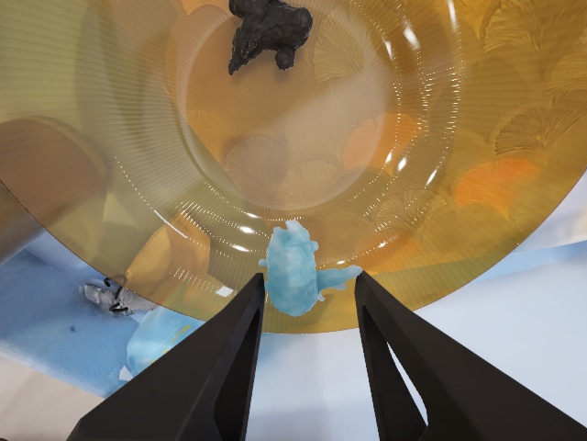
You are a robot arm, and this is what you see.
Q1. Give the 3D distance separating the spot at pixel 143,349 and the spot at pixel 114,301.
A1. Looks like 0.069 meters.

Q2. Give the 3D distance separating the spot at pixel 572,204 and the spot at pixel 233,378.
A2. Looks like 0.254 meters.

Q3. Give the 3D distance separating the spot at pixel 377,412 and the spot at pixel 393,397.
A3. Looks like 0.009 meters.

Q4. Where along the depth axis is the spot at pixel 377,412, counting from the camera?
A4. Approximately 0.085 meters.

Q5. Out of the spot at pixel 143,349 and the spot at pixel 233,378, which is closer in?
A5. Should be the spot at pixel 233,378.

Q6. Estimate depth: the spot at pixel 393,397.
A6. 0.083 meters.

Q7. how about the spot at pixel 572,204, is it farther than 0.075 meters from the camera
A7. Yes.

